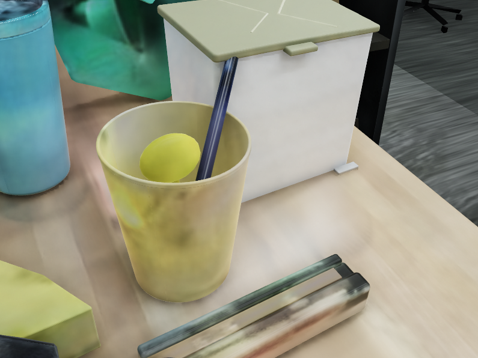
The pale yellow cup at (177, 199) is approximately 0.09 meters in width.
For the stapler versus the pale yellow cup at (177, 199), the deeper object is the stapler.
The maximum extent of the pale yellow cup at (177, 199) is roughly 0.14 meters.
